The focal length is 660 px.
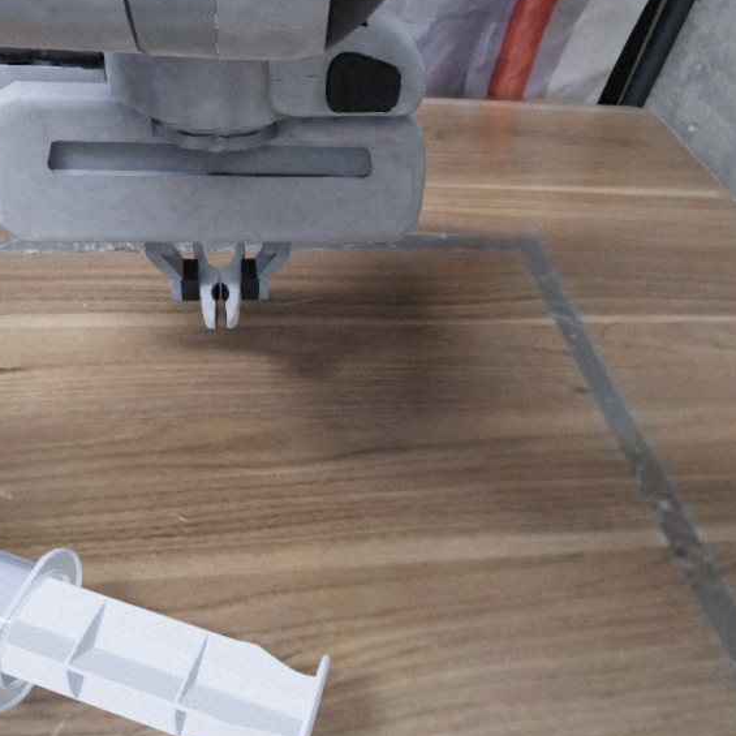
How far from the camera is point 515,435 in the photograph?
0.41 m

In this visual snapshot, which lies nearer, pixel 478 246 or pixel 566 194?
pixel 478 246

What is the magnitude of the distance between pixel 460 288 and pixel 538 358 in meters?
0.08

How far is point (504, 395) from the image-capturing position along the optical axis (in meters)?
0.43

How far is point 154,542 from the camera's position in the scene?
1.081 feet

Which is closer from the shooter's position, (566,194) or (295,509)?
(295,509)

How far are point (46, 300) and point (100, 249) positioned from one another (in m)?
0.06

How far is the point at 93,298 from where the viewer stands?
0.44 metres

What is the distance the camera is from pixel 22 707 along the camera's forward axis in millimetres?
273

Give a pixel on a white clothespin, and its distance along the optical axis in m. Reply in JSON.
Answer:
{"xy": [232, 279], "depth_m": 0.361}

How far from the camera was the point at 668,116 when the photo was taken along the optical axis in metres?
0.74

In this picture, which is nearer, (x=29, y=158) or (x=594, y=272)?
(x=29, y=158)

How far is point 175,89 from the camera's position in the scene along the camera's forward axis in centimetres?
24.1

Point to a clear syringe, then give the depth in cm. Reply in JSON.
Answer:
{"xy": [159, 680], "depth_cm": 25.4}

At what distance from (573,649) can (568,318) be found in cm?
24.1

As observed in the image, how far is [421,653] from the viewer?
31.3cm

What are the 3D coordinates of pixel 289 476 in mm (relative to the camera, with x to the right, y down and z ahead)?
(-44, 60, 367)

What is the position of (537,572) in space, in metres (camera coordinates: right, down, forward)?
(0.087, 0.105, 0.349)

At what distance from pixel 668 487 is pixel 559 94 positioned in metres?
0.51
